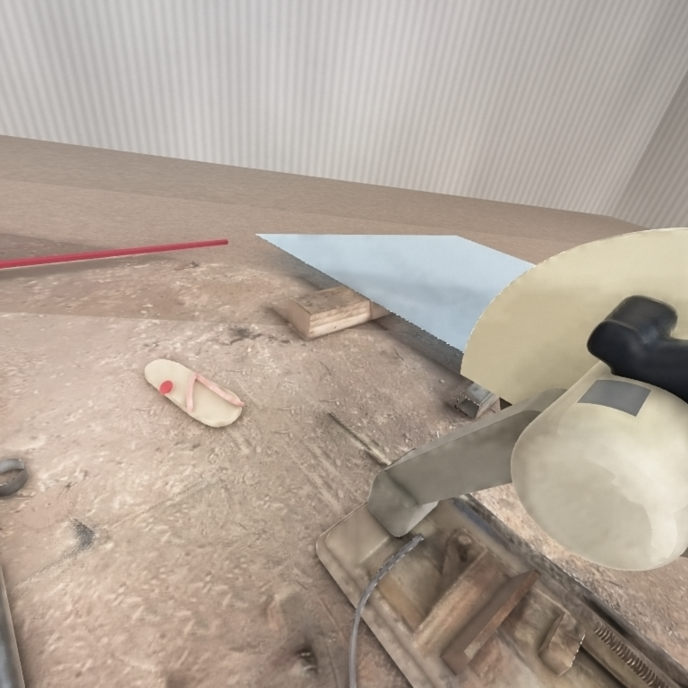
Is the cream sandal at column 202, row 395 less than 100 centimeters out from the lens?
Yes

what depth is the large light blue metal sheet at column 425, row 278 at
(in cm)
About 130.0 centimeters

Say which is nearer to the lens: the brown wooden block at column 333, row 305 or the small steel ring at column 13, row 464.
The small steel ring

Let me know the depth of the point at column 362, row 457. (in cm)
About 65.6 centimeters

